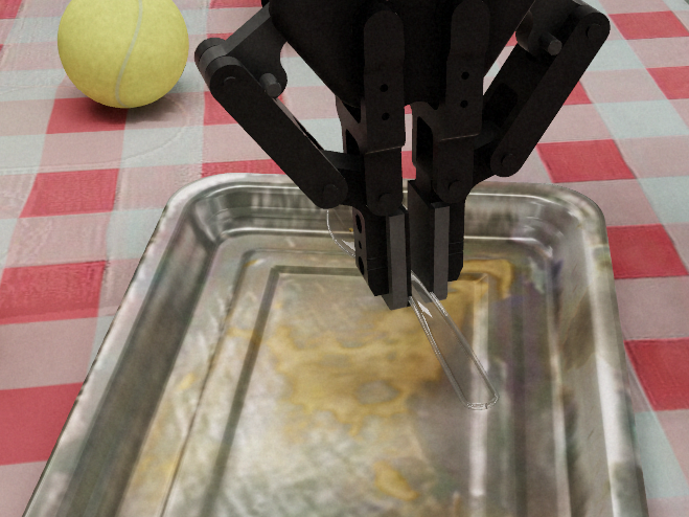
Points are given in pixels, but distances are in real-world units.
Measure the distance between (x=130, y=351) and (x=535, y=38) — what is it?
0.582ft

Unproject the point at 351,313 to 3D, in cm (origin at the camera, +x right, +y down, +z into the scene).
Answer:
(0.3, 2.2, 45.8)

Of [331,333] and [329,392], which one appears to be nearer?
[329,392]

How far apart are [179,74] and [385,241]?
264 millimetres

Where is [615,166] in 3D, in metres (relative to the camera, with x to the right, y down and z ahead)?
(0.129, -0.044, 0.554)

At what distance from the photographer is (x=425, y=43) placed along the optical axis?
1.127 ft

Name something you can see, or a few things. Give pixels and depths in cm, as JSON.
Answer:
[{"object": "spoon", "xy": [462, 380], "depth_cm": 35.1}, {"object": "yellow green tennis ball", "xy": [136, 40], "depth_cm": 57.6}]

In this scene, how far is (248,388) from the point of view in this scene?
422mm

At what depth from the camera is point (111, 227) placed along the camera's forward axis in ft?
1.702

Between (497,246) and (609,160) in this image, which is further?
(609,160)

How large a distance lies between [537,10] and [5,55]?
1.360 ft

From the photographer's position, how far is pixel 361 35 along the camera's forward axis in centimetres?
32.9

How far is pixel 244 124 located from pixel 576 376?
6.12 inches

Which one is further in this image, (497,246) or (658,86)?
(658,86)

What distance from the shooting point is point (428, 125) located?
1.202 ft

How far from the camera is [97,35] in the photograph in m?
0.574

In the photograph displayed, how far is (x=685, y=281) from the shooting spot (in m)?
0.473

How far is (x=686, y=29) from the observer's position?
691 mm
